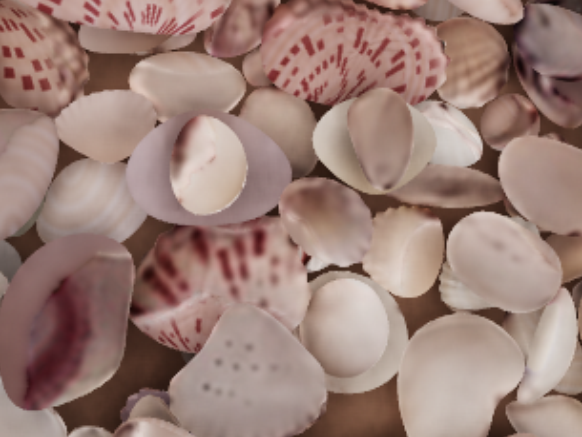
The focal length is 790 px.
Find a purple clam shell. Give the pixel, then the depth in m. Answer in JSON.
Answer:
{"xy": [79, 313], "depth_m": 0.165}

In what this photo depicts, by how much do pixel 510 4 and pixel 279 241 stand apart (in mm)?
73

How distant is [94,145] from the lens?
178 mm

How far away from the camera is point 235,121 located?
0.576 feet

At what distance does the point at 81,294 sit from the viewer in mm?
165

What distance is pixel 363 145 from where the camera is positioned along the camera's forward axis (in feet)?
0.583

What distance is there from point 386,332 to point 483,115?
56mm

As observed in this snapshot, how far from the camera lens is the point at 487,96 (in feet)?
0.640

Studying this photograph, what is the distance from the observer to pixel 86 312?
0.543 feet

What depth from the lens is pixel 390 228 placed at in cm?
18.9

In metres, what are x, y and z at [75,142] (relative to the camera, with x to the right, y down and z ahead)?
(-0.049, -0.018, 0.176)

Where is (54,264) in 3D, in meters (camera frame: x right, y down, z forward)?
(-0.050, 0.010, 0.163)

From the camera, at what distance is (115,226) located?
175mm
